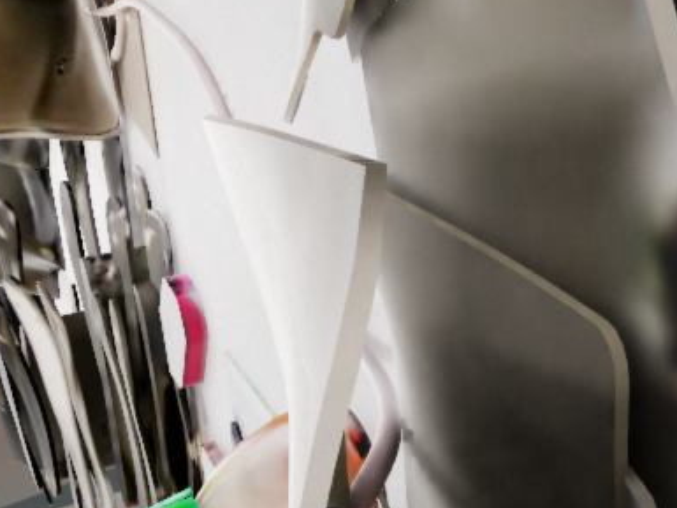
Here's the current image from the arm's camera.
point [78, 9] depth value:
97.8 cm
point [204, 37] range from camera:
56.6 cm
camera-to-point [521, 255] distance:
18.5 cm
